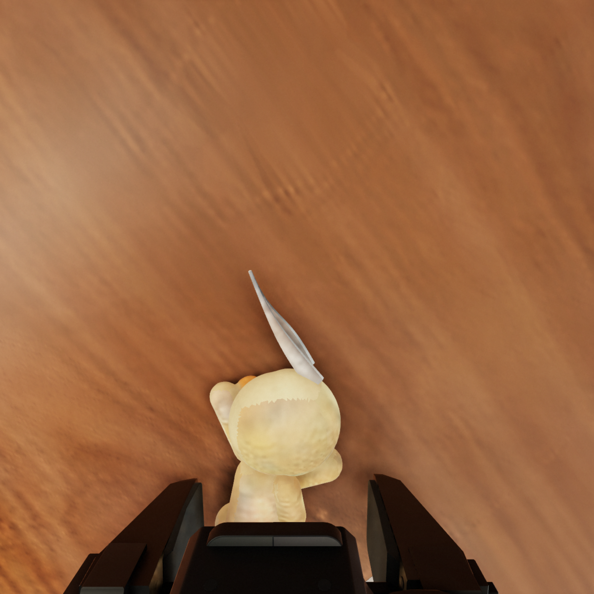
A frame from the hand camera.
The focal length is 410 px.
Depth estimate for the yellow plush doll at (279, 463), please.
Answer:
11.0 centimeters
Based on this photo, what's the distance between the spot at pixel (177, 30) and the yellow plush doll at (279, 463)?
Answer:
12.7 centimeters
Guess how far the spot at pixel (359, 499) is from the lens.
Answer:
14.5 centimeters
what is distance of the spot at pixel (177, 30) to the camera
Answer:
12.1 centimeters
